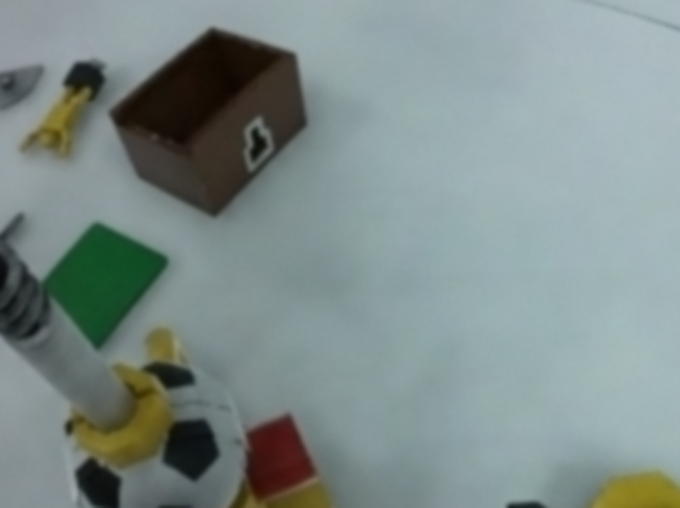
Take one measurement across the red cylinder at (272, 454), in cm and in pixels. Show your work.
Real size: about 2.1 cm
Edges: (260, 422), (287, 491)
Size in pixels = sqrt((287 - 260)^2 + (491 - 422)^2) = 74 px
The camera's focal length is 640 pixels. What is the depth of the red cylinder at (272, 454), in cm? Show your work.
Depth = focal length * real size / size in pixels = 640 * 2.1 / 74 = 18.2 cm
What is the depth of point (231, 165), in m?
0.298
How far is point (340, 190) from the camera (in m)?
0.310
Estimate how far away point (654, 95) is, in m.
0.326
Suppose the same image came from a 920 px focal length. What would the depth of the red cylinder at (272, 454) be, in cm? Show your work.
Depth = focal length * real size / size in pixels = 920 * 2.1 / 74 = 26.1 cm
